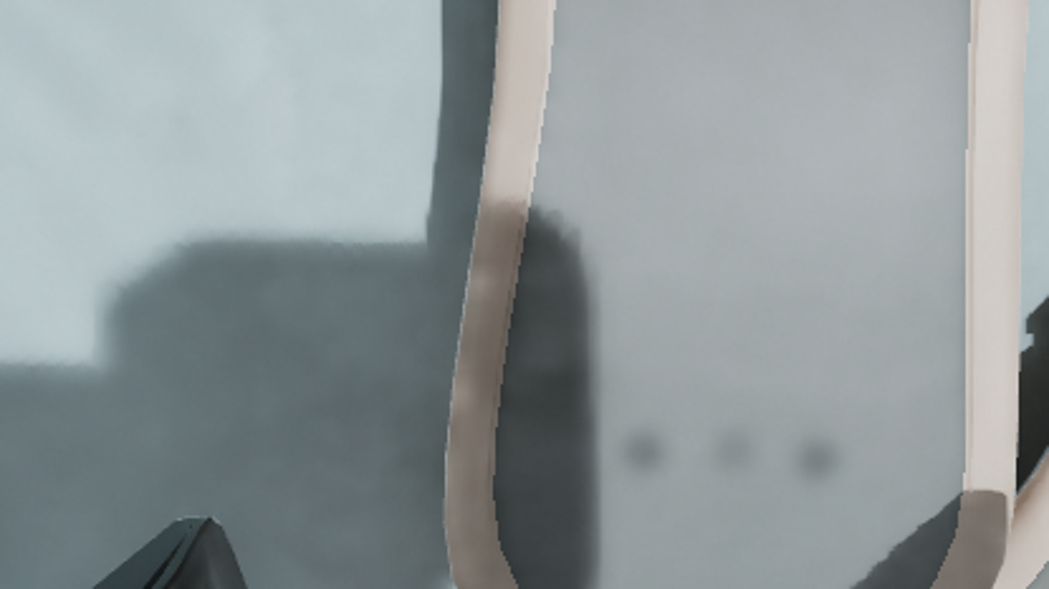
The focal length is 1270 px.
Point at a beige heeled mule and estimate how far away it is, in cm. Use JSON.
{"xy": [830, 226], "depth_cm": 11.7}
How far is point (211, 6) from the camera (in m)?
0.158
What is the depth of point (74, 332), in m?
0.167
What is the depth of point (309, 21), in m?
0.161
